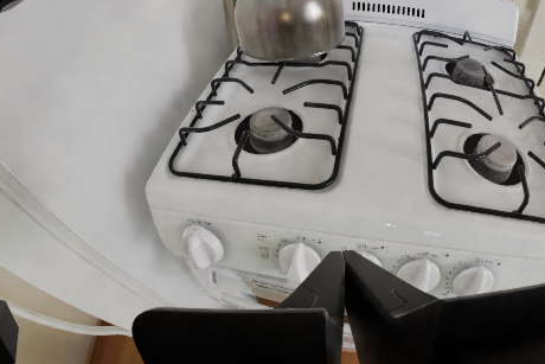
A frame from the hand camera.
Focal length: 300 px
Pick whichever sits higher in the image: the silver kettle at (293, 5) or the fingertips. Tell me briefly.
In the image, the silver kettle at (293, 5) appears higher than the fingertips.

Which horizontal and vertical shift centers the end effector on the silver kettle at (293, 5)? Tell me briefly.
Roughly 1.5 inches to the left and 8.7 inches up.

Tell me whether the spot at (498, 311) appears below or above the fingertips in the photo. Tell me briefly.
The spot at (498, 311) appears below the fingertips in the photo.

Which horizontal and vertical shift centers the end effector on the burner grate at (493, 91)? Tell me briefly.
Roughly 10.4 inches to the right and 4.3 inches up.

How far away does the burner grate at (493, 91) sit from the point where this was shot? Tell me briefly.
About 14.9 inches from the camera.

